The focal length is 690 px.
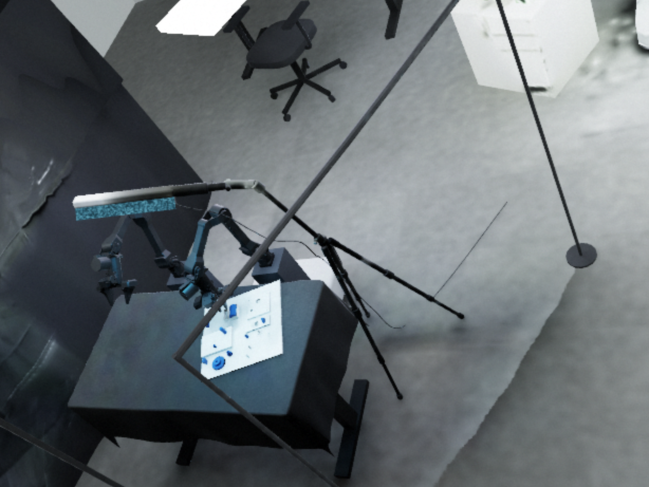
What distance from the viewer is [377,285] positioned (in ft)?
12.211

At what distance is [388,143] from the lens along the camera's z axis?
4.406 metres

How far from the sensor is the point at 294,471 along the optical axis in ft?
10.682

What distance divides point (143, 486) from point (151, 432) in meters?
0.723

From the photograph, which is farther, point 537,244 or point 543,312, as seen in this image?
point 537,244

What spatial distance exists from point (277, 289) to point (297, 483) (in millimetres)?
960

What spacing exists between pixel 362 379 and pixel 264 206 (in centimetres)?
163.5

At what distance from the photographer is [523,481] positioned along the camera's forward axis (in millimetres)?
2755

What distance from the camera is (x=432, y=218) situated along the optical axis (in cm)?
384.0

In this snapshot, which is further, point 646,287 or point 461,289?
point 461,289

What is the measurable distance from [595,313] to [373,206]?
1.492 metres

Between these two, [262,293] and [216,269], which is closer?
[262,293]

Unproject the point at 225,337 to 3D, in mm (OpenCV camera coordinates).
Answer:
(-418, 398, 2903)

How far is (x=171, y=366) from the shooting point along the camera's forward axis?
297.5cm

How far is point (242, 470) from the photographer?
11.127ft

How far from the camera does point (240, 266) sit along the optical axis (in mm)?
4328

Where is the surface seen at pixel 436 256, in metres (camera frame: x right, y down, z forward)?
(0.594, 0.068, 3.664)
